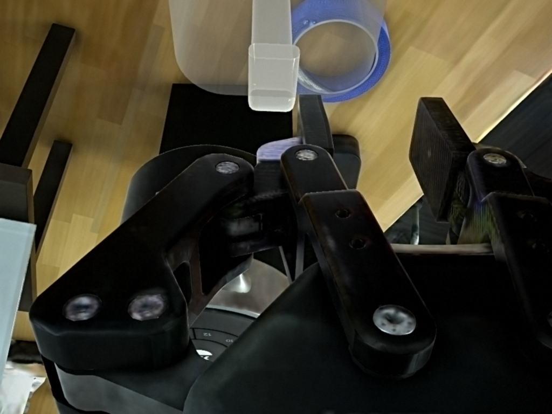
**What forward distance along the gripper's pointing direction separates the fingertips from point (0, 179) in centimeters?**
16.1

**camera to point (0, 256) distance pls
Answer in centimeters.**
38.5

**how far is point (0, 179) off the gripper centerline, left or right in centimeters? Positive means left.**
+21.6

**Give me the range from the camera to point (542, 39). Answer in centimeters.**
50.5

**L/R offset to point (542, 39) from the tips in centimeters? Count left as positive.**
-22.3

